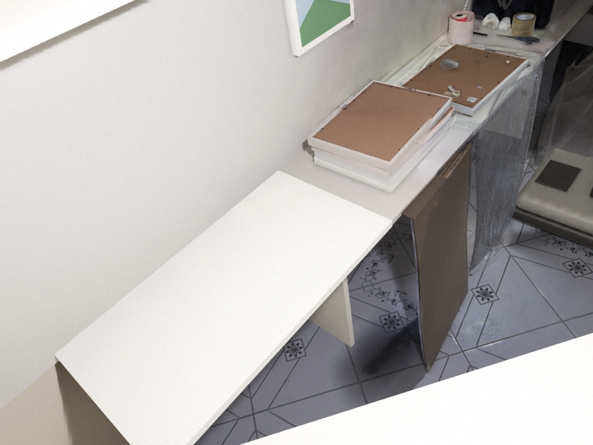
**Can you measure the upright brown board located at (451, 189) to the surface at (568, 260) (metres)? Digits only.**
0.97

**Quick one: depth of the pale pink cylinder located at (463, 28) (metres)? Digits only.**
2.04

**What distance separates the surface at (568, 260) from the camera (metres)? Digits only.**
2.16

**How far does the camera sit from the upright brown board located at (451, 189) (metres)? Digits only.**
1.60

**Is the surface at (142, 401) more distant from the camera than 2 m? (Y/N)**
N

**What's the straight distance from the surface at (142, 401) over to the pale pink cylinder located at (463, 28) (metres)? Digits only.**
1.95

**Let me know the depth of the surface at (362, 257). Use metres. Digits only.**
1.32

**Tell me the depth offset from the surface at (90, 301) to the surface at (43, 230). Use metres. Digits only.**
-0.18

